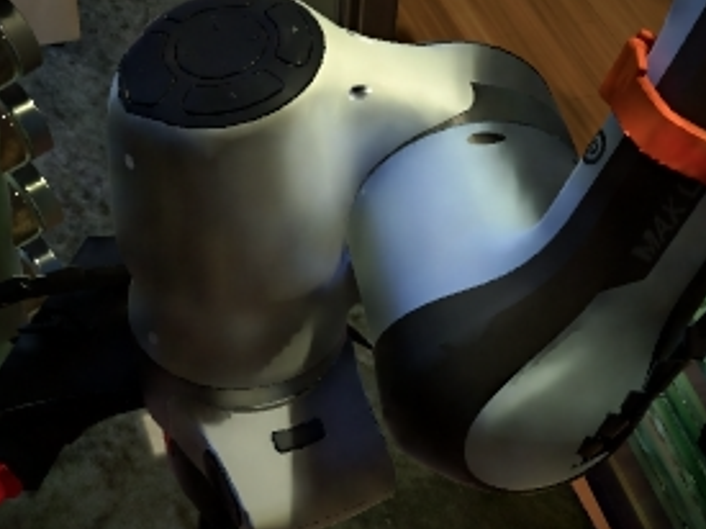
Operator: how about point <414, 268>, is it farther than 34cm from the camera
Reply YES or NO.
Robot: YES
Operator: Straight-line distance, point <437, 188> to point <437, 288>, in cm? Roughly is fine.
Robot: Close to 4cm.
Operator: How much further from the lens than point <635, 216> is point <437, 188>, in cm? Roughly is fine.
Robot: By about 7cm.
Operator: please estimate depth for point <337, 163>
(Unit: cm) Roughly is fine.
Robot: It's roughly 50cm from the lens.
Operator: Checking: how far is point <165, 157> from my camera right now, in cm? Roughly is fine.
Robot: I'd say 48cm.
Operator: Work out how far point <635, 216> is from point <293, 324>. (Unit: cm) Roughly is fine.
Robot: Roughly 16cm in a straight line.
Operator: What's the distance between point <165, 157> and point <414, 268>, in cm? Roughly is fine.
Robot: It comes to 9cm.
Operator: Estimate depth: point <437, 288>. (Unit: cm) Roughly is fine.
Robot: I'd say 47cm.
